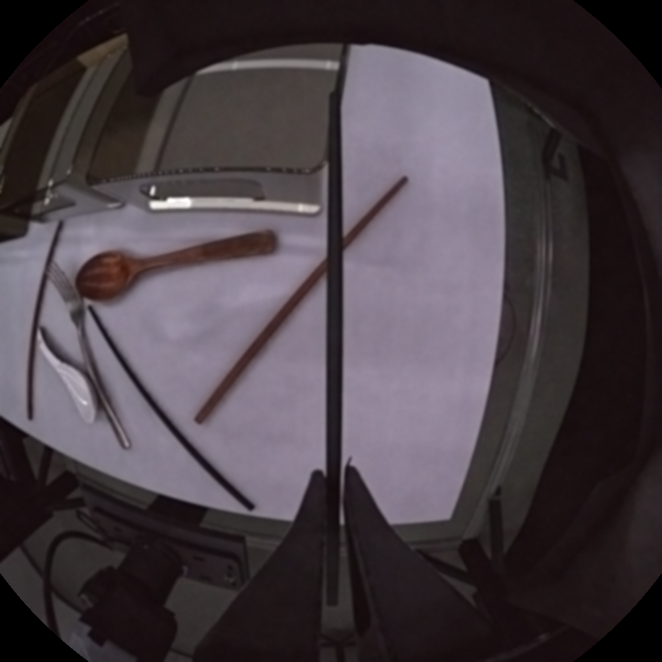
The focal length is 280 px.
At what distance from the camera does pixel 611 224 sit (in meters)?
0.655

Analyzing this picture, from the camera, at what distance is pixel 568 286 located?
0.823m

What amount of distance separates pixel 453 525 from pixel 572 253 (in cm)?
122.9

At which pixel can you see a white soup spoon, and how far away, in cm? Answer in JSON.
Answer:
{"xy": [81, 387], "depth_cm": 19.6}

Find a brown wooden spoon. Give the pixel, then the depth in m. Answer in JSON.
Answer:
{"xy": [115, 277], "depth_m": 0.188}

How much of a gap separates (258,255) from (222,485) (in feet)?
0.626

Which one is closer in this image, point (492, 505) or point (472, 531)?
point (492, 505)

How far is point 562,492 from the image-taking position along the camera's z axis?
2.468ft

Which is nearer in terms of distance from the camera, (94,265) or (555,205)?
(94,265)

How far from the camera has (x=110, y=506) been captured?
213 millimetres

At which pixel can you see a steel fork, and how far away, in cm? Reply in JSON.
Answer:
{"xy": [77, 306], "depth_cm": 18.9}

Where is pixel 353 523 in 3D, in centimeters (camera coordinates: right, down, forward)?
(0.6, 4.9, 6.0)

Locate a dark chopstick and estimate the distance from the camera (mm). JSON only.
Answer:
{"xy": [334, 161], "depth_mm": 80}

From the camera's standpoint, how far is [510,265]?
81.6 cm

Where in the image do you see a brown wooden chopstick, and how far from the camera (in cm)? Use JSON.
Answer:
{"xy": [209, 407], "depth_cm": 19.6}

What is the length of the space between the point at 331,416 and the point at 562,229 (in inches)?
48.52

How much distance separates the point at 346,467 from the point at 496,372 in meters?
0.956

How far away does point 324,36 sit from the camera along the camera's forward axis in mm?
10

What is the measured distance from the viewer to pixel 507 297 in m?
0.818

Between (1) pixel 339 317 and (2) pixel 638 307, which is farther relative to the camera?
(2) pixel 638 307

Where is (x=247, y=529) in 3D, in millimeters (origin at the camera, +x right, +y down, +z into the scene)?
(-342, 813, 922)

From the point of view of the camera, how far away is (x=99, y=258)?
18.0cm
